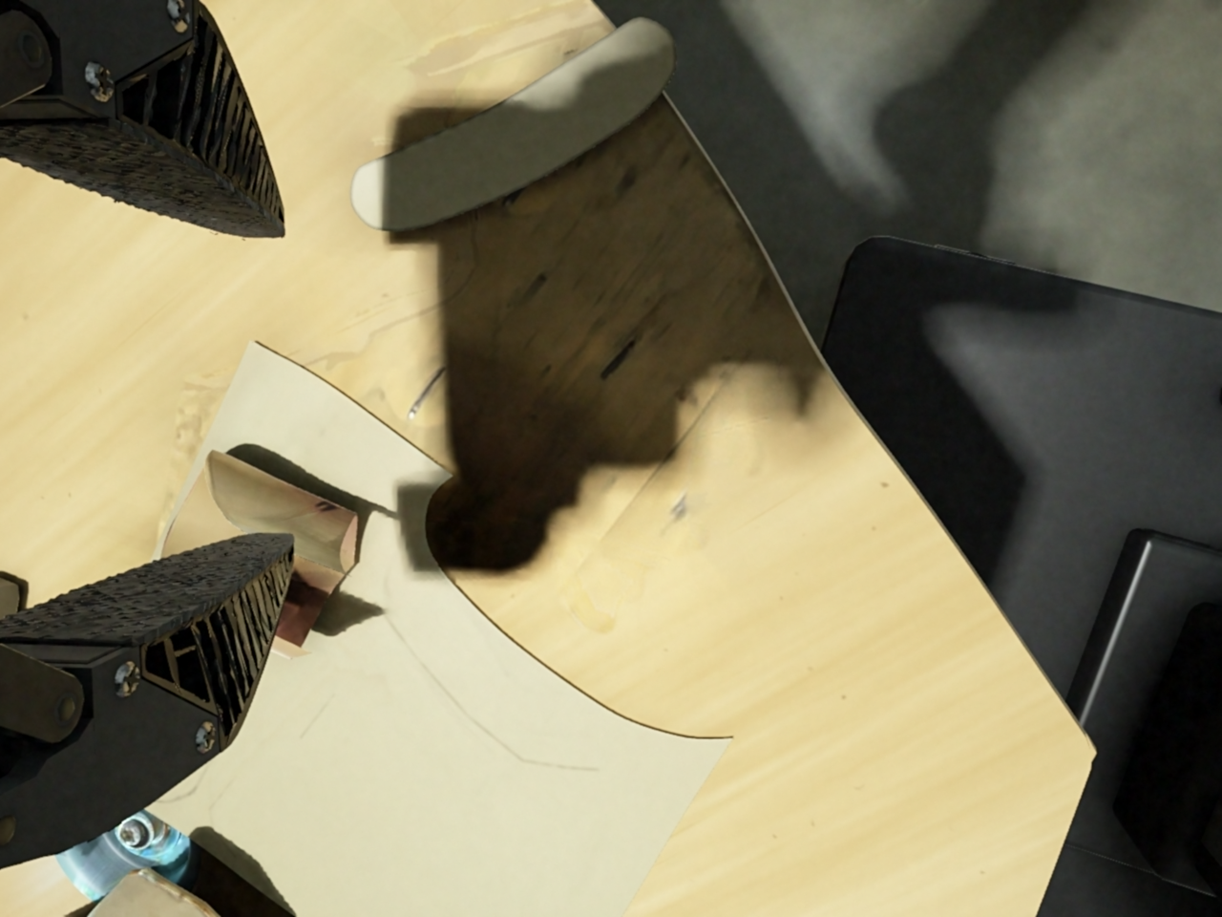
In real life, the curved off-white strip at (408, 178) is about 9 centimetres long.
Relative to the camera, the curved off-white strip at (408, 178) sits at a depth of 23 centimetres.
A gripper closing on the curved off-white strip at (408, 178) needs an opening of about 2 centimetres.
